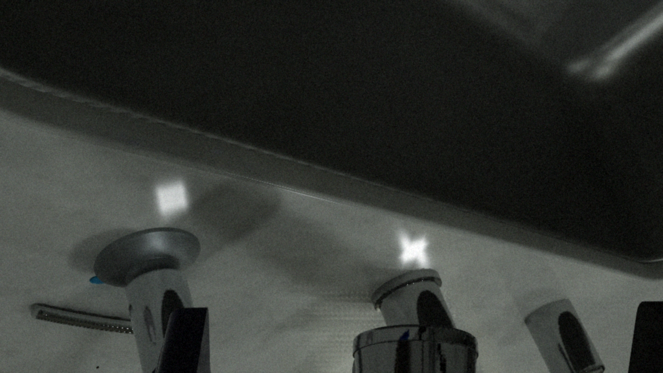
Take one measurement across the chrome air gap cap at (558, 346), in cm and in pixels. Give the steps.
Real span ~ 4.3 cm
Edges: (541, 355), (587, 332)
Span in pixels = sqrt((587 - 541)**2 + (355 - 332)**2) = 51 px
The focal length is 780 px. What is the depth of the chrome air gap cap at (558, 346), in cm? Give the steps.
Distance from the camera = focal length * real span / span in pixels = 780 * 4.3 / 51 = 65.8 cm
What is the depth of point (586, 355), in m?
0.637
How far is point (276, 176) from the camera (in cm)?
37.0
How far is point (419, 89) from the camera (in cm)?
55.6
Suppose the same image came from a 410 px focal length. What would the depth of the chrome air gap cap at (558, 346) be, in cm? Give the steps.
Distance from the camera = focal length * real span / span in pixels = 410 * 4.3 / 51 = 34.6 cm
